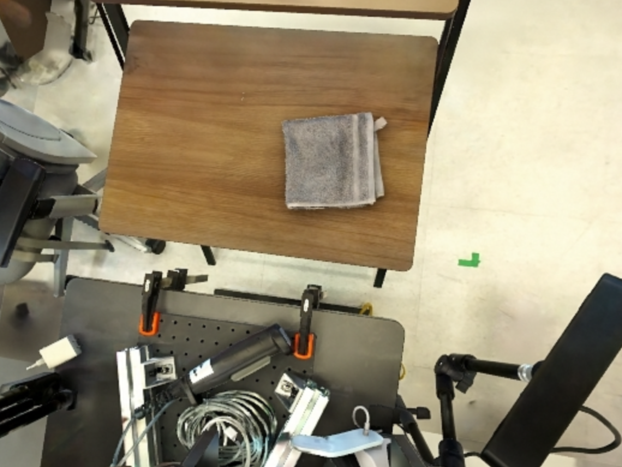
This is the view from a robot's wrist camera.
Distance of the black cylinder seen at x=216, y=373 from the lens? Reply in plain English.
About 51.9 cm.
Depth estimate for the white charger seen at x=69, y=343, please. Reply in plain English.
58.3 cm or so.
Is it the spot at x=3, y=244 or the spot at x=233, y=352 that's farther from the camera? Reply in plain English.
the spot at x=3, y=244
